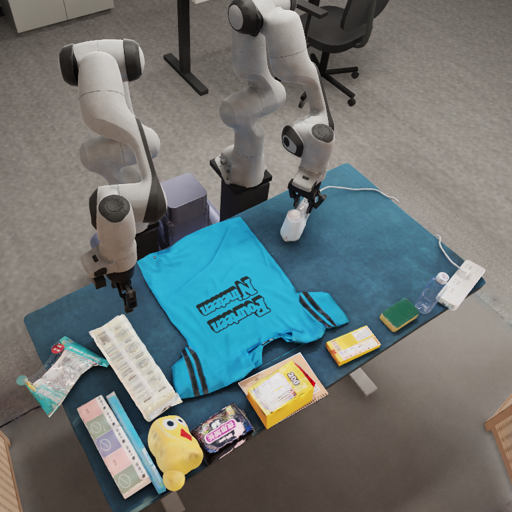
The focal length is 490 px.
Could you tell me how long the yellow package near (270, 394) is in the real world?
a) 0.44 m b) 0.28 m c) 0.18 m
c

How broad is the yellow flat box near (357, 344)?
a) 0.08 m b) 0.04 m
a

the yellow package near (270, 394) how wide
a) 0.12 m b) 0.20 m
a

